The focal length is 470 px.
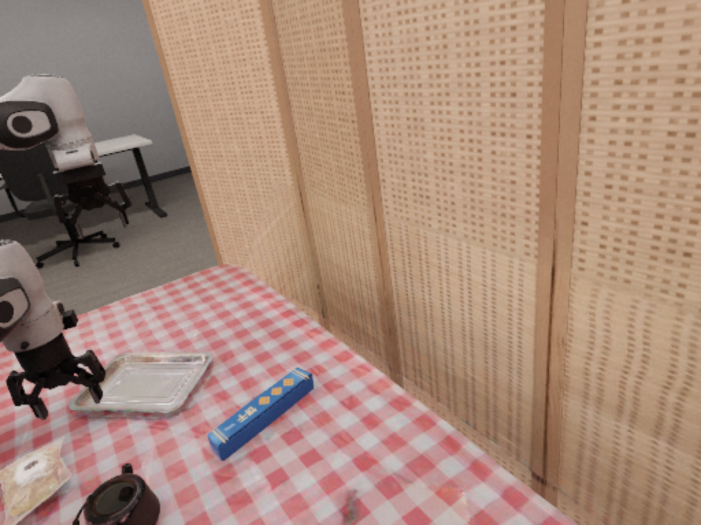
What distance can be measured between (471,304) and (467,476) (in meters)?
0.44

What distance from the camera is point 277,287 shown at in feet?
6.48

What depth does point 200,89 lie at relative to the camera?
1.71 m

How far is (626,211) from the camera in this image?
0.72m

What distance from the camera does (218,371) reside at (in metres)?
1.01

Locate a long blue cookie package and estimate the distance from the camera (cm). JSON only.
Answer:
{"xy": [227, 432], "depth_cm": 78.9}

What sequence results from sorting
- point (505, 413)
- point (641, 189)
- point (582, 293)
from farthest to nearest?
point (505, 413) > point (582, 293) > point (641, 189)

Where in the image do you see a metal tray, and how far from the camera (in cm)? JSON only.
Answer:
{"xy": [138, 384], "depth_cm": 100.1}

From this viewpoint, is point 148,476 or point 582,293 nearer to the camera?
point 148,476

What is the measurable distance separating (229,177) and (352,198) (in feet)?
2.34

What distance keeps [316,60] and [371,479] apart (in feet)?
3.37

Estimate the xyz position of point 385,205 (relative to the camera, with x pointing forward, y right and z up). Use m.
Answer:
(1.185, 0.088, 0.144)

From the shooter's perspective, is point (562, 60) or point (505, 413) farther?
point (505, 413)

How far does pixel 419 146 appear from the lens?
1.01 metres

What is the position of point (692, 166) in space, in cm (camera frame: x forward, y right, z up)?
(62.9, 46.0, 13.0)

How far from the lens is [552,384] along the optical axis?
952mm

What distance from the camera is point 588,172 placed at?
74.0 cm

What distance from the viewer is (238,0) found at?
145.7 cm

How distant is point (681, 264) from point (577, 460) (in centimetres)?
50.8
